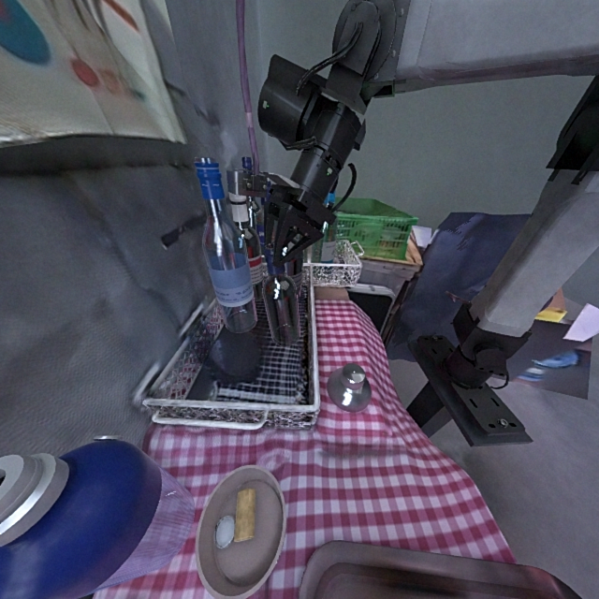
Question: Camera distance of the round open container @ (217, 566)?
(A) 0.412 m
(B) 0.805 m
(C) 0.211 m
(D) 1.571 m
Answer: C

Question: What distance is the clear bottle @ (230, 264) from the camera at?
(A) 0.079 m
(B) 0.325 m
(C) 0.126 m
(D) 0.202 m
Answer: B

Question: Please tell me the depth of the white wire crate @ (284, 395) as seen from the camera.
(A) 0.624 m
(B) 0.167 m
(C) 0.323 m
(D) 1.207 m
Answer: C

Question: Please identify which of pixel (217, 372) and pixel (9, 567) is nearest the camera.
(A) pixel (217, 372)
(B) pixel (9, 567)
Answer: B

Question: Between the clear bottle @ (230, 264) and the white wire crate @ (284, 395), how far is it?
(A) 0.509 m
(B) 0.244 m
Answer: B

